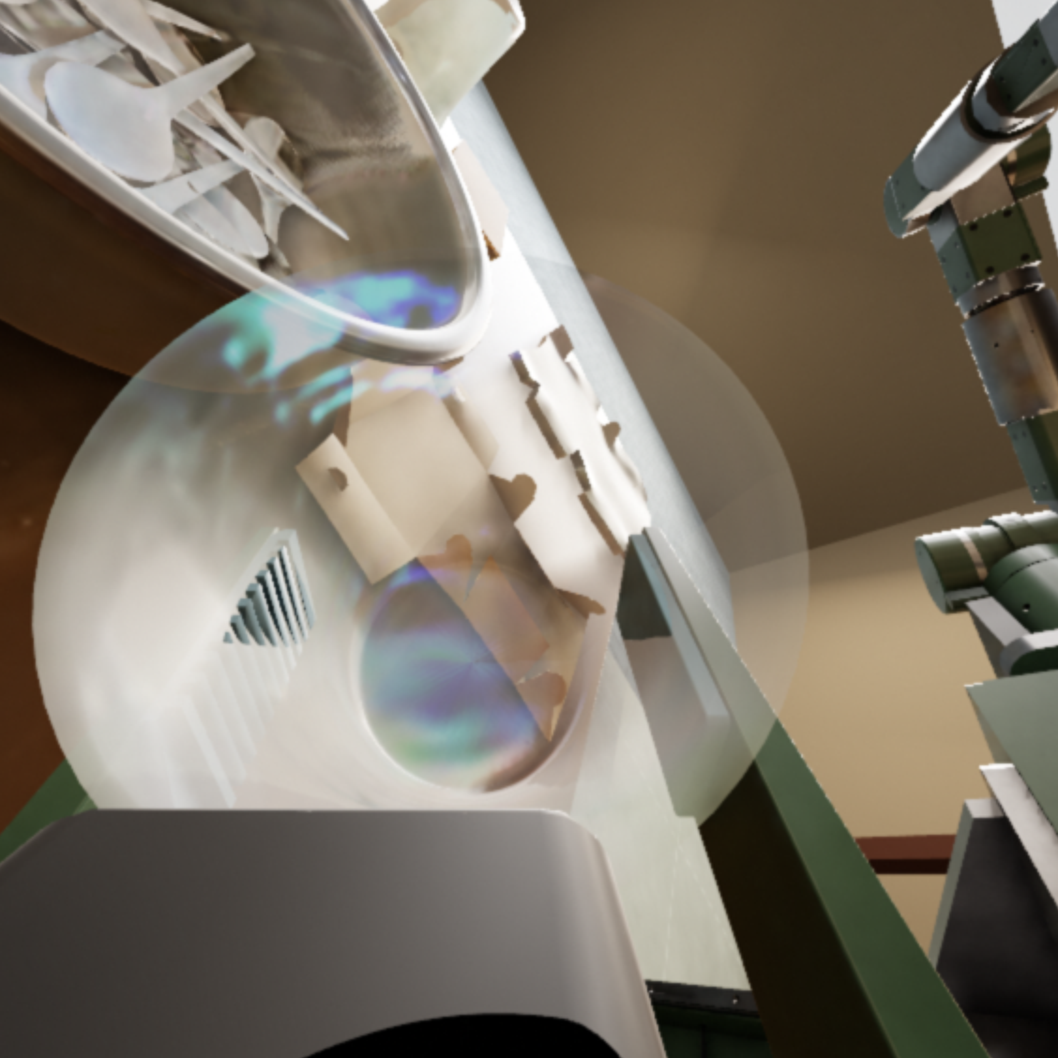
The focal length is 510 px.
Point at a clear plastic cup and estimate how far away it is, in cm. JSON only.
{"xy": [441, 529], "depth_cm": 14.7}
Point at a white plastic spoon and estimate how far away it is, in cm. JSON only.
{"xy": [139, 151], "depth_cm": 21.1}
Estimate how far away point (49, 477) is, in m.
0.19
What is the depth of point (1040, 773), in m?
0.28
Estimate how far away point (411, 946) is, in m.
0.01
